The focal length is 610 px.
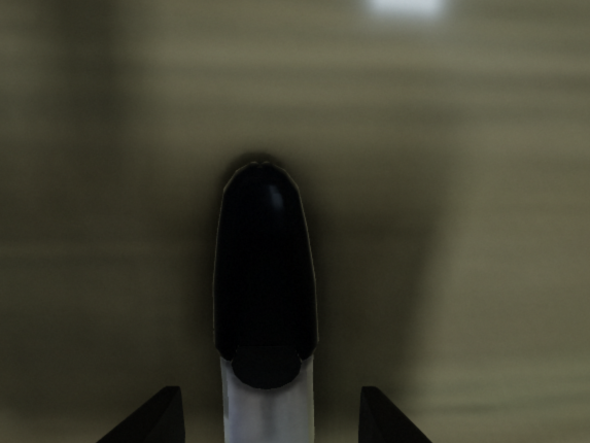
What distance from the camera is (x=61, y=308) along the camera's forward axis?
12.0 cm

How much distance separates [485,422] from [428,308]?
3.7 cm

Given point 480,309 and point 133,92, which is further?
point 480,309

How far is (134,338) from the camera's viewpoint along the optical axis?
0.12 metres

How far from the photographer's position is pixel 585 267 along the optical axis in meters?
0.12

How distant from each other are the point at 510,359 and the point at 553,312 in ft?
0.05

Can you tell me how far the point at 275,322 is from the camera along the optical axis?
4.29 inches

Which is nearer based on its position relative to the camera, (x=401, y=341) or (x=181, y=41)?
(x=181, y=41)

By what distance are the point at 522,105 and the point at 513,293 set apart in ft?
0.13

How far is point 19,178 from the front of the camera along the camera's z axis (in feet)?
0.35

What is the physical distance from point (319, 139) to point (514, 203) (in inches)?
1.45

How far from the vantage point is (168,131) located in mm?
101

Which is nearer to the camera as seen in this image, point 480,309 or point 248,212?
point 248,212

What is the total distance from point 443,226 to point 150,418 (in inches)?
2.38

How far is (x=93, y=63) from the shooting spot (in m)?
0.10

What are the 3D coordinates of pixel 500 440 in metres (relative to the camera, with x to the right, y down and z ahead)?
(0.048, 0.051, 0.141)

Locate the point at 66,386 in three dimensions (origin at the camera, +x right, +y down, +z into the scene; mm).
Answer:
(-50, 36, 131)

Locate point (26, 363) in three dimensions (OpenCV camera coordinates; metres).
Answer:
(-0.057, 0.030, 0.127)

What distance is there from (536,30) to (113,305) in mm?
89

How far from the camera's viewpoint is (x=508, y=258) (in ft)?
0.38

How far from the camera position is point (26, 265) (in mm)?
115
